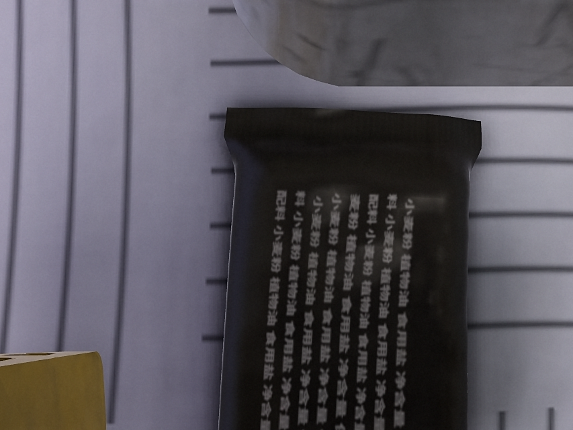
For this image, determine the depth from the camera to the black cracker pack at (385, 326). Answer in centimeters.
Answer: 17.4 cm
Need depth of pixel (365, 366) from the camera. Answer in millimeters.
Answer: 173 mm
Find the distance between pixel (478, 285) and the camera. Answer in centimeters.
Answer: 19.1 cm
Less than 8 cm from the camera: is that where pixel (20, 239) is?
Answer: no
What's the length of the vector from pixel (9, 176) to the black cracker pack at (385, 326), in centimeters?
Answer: 9.4 cm
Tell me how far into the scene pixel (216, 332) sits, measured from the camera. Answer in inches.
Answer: 7.4 in
